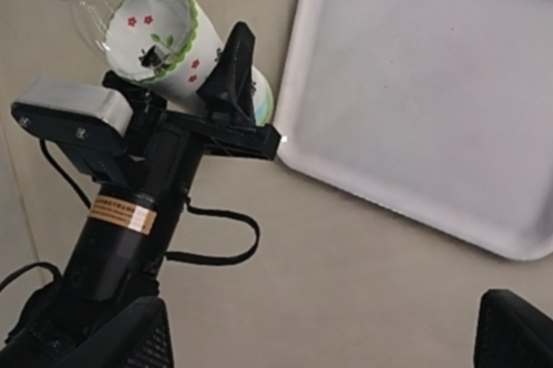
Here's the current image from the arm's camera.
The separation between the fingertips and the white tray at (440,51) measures 13.4 inches.
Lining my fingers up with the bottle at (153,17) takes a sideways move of 3.6 inches to the left.
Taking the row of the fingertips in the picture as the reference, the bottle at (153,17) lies above it.
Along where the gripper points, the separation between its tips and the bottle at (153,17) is 9.0 inches.
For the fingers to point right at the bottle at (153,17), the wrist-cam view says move up.
